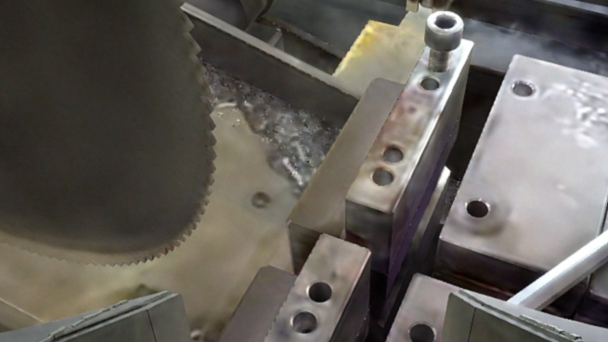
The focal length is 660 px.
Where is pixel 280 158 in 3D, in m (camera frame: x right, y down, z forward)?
(-0.025, -0.013, 0.719)

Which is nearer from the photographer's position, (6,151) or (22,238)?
(6,151)

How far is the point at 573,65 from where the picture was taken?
1.902 feet

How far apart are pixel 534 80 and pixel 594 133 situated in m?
0.037

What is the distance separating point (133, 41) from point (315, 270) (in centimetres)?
9.9

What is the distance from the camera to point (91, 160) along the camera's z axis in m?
0.300

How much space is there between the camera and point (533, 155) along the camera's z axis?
26.0 cm

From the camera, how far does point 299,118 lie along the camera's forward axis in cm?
74.2

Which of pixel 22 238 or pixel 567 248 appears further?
pixel 22 238

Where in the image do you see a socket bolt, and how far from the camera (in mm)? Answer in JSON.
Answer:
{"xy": [449, 33], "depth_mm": 274}

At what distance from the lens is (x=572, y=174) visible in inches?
9.95

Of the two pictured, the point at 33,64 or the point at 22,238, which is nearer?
the point at 33,64

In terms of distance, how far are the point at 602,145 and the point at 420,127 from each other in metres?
0.073

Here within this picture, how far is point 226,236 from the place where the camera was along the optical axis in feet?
2.157

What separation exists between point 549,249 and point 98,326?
19.4 cm

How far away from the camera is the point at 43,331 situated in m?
0.066

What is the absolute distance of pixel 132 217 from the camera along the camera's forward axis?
0.326 metres

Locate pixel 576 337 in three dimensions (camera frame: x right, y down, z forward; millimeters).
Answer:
(24, 15, 56)
